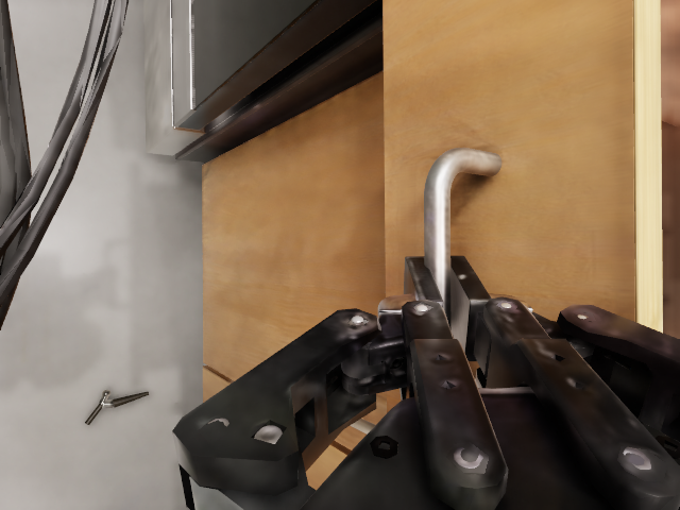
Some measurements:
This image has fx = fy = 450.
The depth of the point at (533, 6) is 6 in.
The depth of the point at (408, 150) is 8 in.
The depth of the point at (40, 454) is 29 in.
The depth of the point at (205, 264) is 30 in.
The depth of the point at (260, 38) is 15 in.
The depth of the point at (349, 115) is 17 in.
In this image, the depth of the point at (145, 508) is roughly 32 in.
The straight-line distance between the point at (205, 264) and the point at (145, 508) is 19 in.
